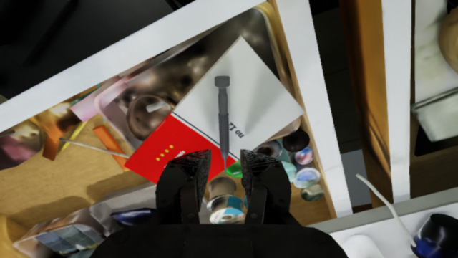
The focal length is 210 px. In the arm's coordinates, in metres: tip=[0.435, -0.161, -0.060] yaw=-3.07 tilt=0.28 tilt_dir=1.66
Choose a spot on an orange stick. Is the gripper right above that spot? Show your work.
Orange stick: at (110, 144)
Where the gripper would land: (225, 151)
Error right in the picture ≈ -0.150 m
Error up in the picture ≈ -0.031 m (measured parallel to the ground, though from here the point appears above the landing spot)
Picture right, in the arm's axes = (cos(yaw), sin(yaw)) = (cos(-3.07), sin(-3.07)) = (-0.997, -0.072)
Picture up, in the arm's axes = (-sin(yaw), cos(yaw)) = (0.072, -0.997)
Move = error right * picture right + error up * picture up = -0.150 * (-0.997, -0.072) + (-0.031) * (0.072, -0.997) = (0.147, 0.042) m
Goal = tip + move = (0.435, -0.161) + (0.147, 0.042) = (0.582, -0.119) m
Distance to move = sqrt(0.147^2 + 0.042^2) = 0.153 m
Lined up (within 0.02 m)? 0.153 >= 0.02, so no
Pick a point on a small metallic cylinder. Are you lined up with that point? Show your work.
Small metallic cylinder: at (220, 189)
Where the gripper would land: (225, 151)
Error right in the picture ≈ -0.010 m
Error up in the picture ≈ -0.105 m
Picture right, in the arm's axes = (cos(yaw), sin(yaw)) = (cos(-3.07), sin(-3.07)) = (-0.997, -0.072)
Picture up, in the arm's axes = (-sin(yaw), cos(yaw)) = (0.072, -0.997)
Move = error right * picture right + error up * picture up = -0.010 * (-0.997, -0.072) + (-0.105) * (0.072, -0.997) = (0.002, 0.105) m
Goal = tip + move = (0.435, -0.161) + (0.002, 0.105) = (0.437, -0.056) m
Distance to move = sqrt(0.002^2 + 0.105^2) = 0.105 m
Lined up (within 0.02 m)? 0.105 >= 0.02, so no
